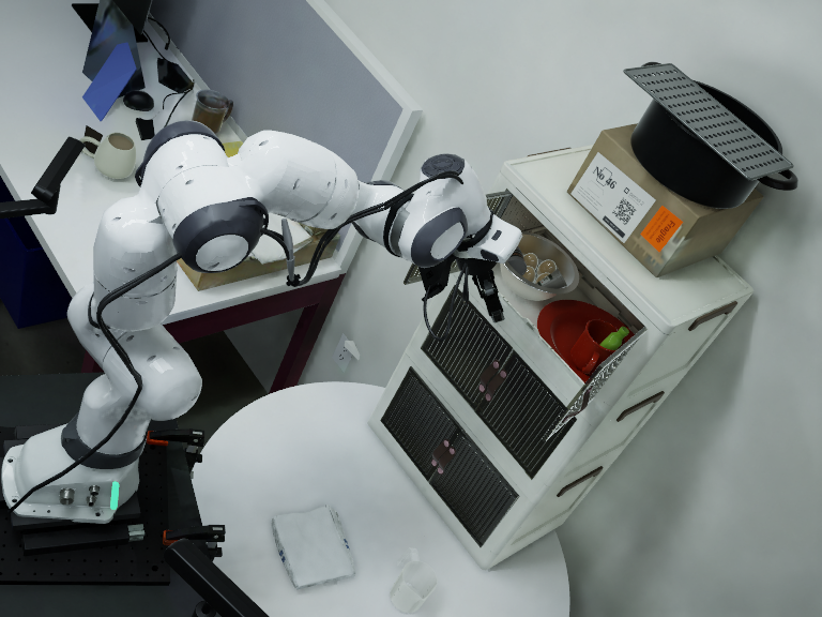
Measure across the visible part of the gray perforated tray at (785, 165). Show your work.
Real size ≈ 30.8 cm
Opposite edges: (643, 66), (772, 173)
Apparent size = √((772 − 643)² + (173 − 66)²) = 168 px
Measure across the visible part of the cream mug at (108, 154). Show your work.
Real size ≈ 11.3 cm
Opposite edges: (106, 137), (112, 178)
Apparent size = √((112 − 106)² + (178 − 137)²) = 41 px
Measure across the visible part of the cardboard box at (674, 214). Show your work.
Real size ≈ 32.9 cm
Opposite edges: (583, 161), (726, 245)
Apparent size = √((726 − 583)² + (245 − 161)²) = 166 px
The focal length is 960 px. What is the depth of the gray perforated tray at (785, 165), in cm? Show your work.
Distance = focal length × real size / apparent size = 960 × 30.8 / 168 = 176.0 cm
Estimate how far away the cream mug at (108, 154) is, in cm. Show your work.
Distance = focal length × real size / apparent size = 960 × 11.3 / 41 = 264.6 cm
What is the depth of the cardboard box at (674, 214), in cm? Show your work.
Distance = focal length × real size / apparent size = 960 × 32.9 / 166 = 190.3 cm
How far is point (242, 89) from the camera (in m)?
2.953
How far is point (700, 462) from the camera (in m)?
2.082
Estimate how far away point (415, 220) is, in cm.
147.5
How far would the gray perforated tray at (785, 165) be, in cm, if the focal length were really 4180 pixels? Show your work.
Distance = focal length × real size / apparent size = 4180 × 30.8 / 168 = 766.3 cm
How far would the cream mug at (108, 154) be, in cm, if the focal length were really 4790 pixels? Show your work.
Distance = focal length × real size / apparent size = 4790 × 11.3 / 41 = 1320.2 cm
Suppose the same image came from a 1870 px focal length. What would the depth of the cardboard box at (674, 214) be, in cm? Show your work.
Distance = focal length × real size / apparent size = 1870 × 32.9 / 166 = 370.6 cm
